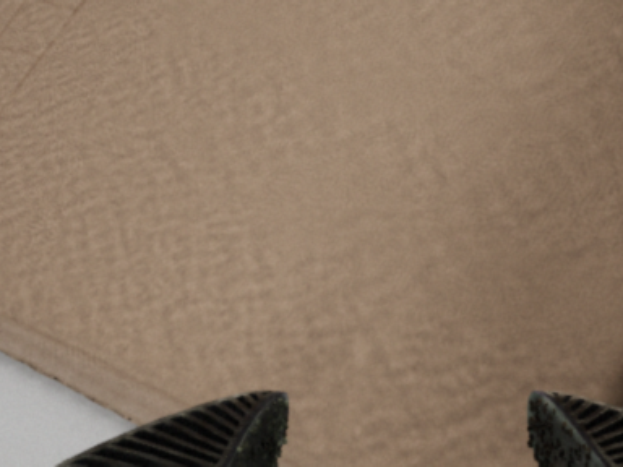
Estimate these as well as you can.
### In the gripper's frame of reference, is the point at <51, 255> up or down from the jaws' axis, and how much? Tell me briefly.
You'd move 0.021 m down.

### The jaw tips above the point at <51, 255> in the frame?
No.

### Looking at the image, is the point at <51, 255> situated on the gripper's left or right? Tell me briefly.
Hmm, left.

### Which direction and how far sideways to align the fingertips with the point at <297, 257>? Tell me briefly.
0.034 m left or so.

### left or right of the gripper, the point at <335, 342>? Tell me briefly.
Left.

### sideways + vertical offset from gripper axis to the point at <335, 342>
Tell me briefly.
You'd move 0.019 m left and 0.031 m down.

